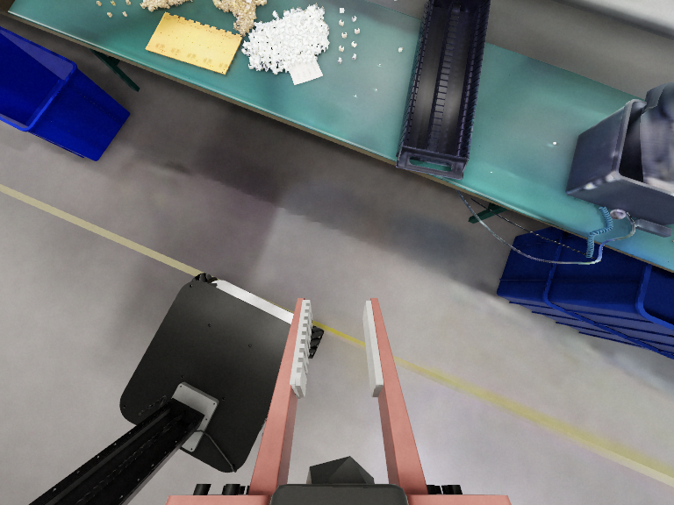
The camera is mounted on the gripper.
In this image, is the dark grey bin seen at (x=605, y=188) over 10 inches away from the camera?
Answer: yes
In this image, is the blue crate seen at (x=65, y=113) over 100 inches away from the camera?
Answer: no
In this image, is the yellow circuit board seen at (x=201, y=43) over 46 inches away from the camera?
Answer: no
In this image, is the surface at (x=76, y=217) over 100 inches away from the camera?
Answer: no
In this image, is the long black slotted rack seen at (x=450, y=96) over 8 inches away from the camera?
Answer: yes
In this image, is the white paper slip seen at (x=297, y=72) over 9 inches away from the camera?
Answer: yes
